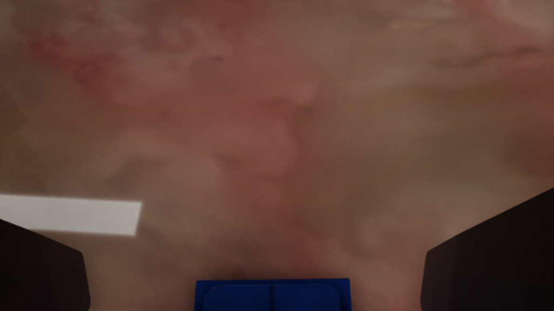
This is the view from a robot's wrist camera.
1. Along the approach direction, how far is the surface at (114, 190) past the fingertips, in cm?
I'd say 4.9 cm.
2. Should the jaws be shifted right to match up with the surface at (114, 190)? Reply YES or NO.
NO
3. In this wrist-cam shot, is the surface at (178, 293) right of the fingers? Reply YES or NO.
NO
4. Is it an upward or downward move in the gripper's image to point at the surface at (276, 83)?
Shift up.
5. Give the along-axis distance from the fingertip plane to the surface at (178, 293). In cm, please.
I'd say 2.6 cm.
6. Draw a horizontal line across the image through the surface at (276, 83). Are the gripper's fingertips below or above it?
In the image, the gripper's fingertips are below the surface at (276, 83).
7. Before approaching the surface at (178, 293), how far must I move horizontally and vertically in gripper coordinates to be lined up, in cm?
It's 2.0 cm left and 2.4 cm down.
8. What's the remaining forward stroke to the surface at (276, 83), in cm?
Close to 7.7 cm.
